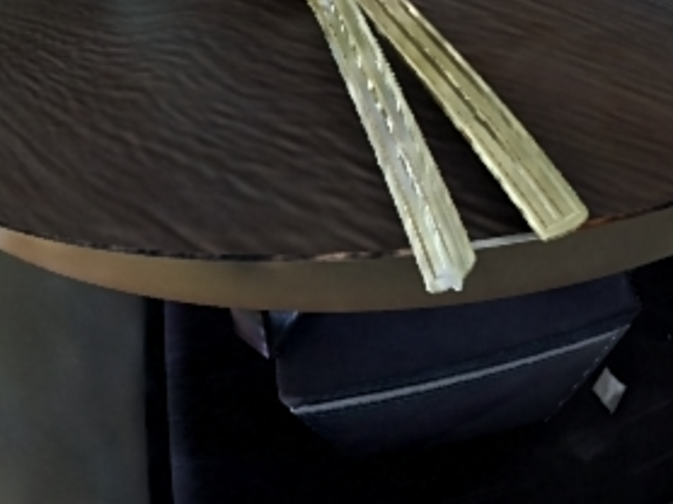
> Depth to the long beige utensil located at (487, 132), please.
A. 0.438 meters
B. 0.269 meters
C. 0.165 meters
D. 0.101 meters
D. 0.101 meters
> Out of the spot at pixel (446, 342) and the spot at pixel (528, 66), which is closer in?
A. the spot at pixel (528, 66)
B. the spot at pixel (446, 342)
A. the spot at pixel (528, 66)
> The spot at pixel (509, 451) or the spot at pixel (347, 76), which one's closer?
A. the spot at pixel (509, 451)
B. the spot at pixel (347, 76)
B. the spot at pixel (347, 76)
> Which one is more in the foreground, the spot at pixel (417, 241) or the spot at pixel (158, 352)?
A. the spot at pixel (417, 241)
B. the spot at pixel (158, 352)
A. the spot at pixel (417, 241)
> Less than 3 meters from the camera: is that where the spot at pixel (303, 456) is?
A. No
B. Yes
B. Yes
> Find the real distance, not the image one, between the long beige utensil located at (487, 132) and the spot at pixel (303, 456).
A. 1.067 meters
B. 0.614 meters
A. 1.067 meters
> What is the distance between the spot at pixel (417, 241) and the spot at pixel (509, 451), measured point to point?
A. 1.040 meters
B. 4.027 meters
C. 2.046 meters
A. 1.040 meters
